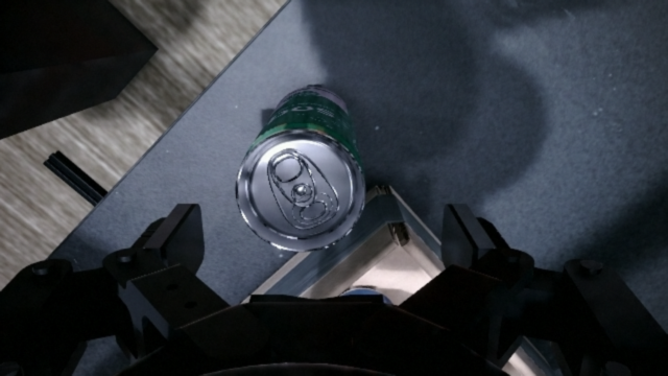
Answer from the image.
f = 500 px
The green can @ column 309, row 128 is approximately 0.050 m in width.
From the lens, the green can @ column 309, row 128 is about 0.189 m away.
